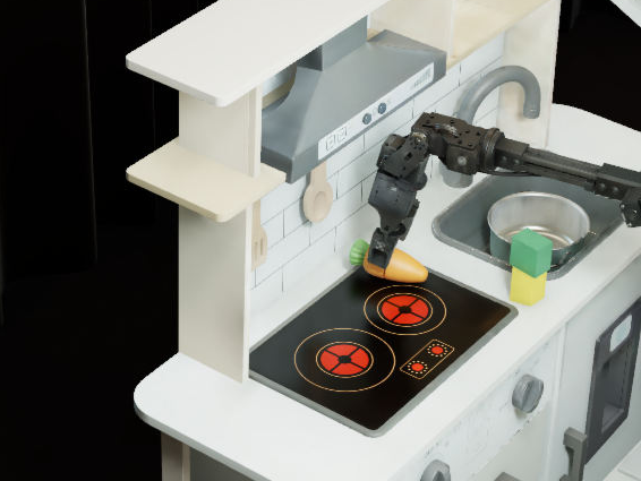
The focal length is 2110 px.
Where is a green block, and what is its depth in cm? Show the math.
Location: (537, 250)
Edge pixels: (512, 242), (550, 263)
Apparent size = √((550 - 512)² + (263 - 242)²) = 43 px
True size ≈ 4.9 cm
Depth = focal length · true size / apparent size = 2110 · 4.9 / 43 = 240.4 cm
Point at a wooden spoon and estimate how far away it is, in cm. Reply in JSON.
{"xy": [322, 202], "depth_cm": 231.6}
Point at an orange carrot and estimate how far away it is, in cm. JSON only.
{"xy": [407, 273], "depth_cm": 235.3}
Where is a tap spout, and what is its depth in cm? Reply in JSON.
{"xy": [486, 82], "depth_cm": 249.7}
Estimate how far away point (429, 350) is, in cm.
227.0
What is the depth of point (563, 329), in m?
2.36
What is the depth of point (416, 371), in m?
2.24
